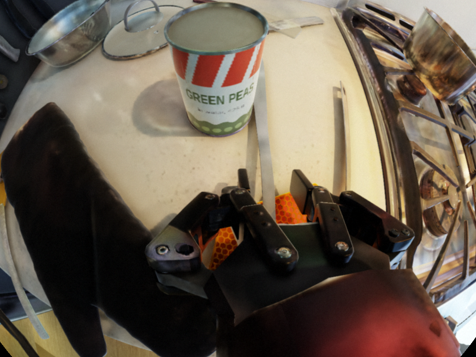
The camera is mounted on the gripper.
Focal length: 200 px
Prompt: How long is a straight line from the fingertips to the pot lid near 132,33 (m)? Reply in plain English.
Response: I estimate 0.310 m.

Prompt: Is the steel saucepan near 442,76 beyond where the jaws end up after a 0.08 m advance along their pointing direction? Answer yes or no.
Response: no

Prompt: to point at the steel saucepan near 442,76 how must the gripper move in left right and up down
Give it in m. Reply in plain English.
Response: Move the gripper 0.292 m right and 0.139 m up.

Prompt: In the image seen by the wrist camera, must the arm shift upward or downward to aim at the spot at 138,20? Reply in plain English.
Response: Head up to aim at the spot at 138,20.

